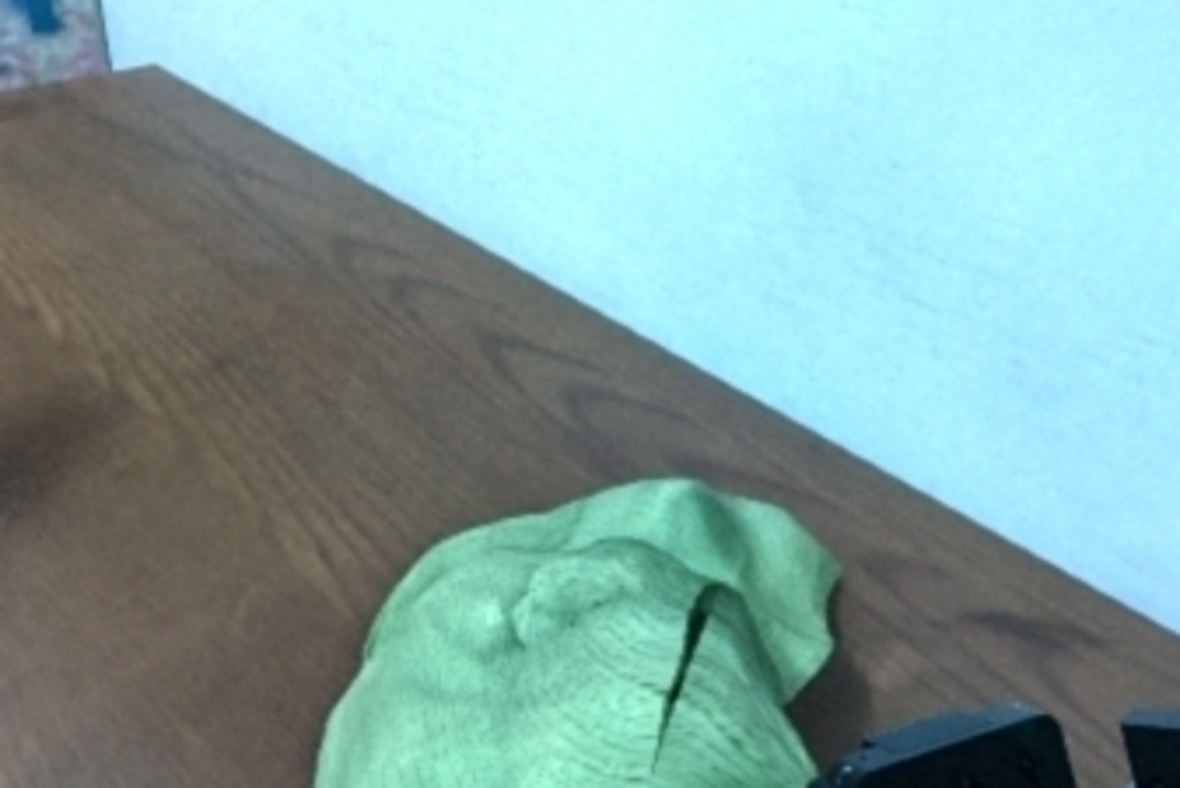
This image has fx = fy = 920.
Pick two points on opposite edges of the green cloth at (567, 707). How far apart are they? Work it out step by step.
True size ≈ 22.5 cm
Edges: (322, 736), (808, 680)
Size in pixels = √((808 - 322)² + (736 - 680)²) = 489 px
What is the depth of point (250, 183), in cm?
92.1
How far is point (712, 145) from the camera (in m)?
0.67
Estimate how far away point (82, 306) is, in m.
0.72
